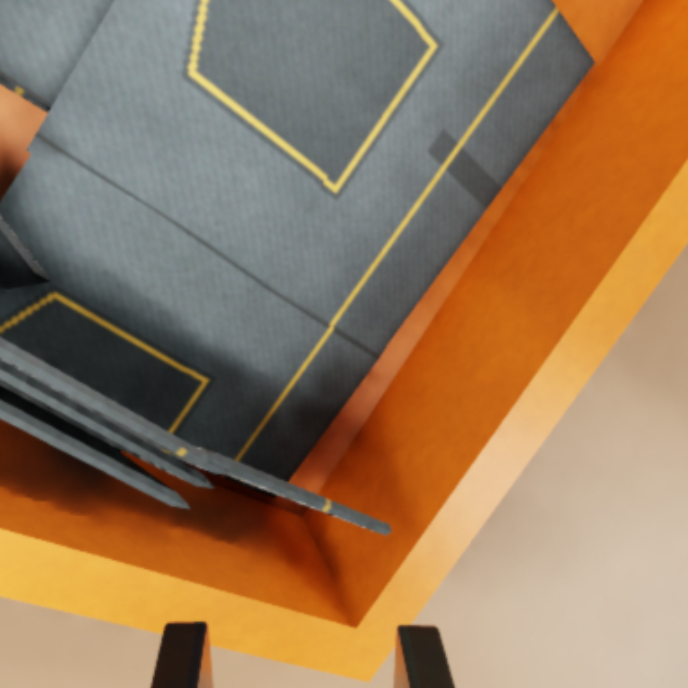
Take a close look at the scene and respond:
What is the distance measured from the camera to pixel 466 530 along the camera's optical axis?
22.5 centimetres

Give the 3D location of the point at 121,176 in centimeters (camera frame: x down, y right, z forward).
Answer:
(-5.4, -7.2, 19.0)

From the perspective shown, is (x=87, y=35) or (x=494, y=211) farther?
(x=494, y=211)

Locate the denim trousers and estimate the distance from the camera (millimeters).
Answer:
(261, 126), 201 millimeters

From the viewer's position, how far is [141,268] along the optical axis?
20.3 centimetres

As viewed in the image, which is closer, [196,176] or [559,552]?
[196,176]

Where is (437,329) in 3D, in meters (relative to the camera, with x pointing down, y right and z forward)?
(-0.006, 0.039, 0.263)

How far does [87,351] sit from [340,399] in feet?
0.349

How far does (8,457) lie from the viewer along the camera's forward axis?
0.625ft

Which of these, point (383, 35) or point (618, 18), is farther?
point (618, 18)

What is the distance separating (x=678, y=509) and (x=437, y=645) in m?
0.354

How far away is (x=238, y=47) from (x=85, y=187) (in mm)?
66

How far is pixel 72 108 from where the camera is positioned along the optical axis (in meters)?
0.179

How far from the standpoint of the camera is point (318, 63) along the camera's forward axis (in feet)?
0.659

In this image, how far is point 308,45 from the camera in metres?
0.198

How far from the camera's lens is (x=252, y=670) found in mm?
313

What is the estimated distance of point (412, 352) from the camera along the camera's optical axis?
270mm

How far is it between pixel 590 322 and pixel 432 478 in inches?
3.06
